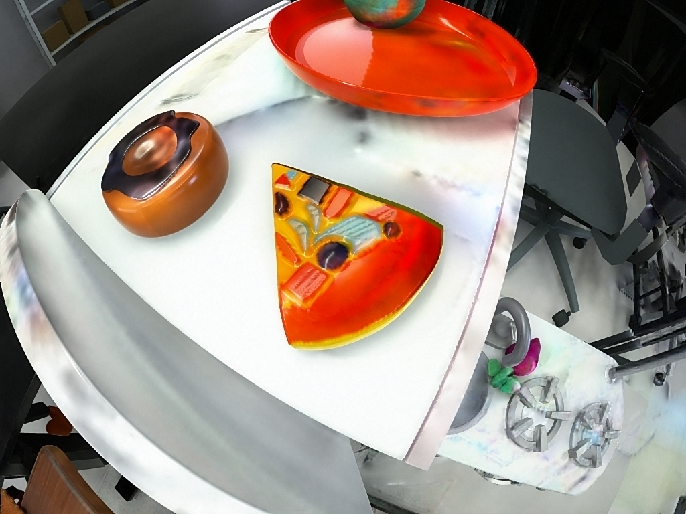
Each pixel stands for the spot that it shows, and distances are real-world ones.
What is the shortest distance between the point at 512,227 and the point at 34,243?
0.191 meters

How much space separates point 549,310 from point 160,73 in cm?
133.9

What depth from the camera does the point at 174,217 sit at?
0.103 metres

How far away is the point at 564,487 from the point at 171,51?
1.136 m

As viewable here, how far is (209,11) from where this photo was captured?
0.531 m

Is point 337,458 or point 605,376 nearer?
point 337,458

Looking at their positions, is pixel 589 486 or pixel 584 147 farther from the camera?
pixel 584 147

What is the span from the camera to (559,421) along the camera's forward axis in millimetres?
387

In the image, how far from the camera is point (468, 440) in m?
0.392

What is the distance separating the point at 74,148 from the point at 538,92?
130.9 centimetres

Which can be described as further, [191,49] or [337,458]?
[191,49]

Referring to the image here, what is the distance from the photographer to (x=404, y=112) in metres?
0.134

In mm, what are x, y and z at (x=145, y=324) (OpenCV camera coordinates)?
(-100, 34, 126)

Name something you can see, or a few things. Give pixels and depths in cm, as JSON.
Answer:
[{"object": "brown toy food", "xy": [165, 184], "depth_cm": 9.5}, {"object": "orange plate", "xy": [445, 43], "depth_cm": 18.2}, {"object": "magenta toy", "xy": [531, 355], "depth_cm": 40.8}]

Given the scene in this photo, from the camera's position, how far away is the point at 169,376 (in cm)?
9.3

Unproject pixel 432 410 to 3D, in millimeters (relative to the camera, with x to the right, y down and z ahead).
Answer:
(29, 50, 86)

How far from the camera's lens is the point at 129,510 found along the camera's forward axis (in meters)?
0.587

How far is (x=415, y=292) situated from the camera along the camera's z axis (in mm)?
91
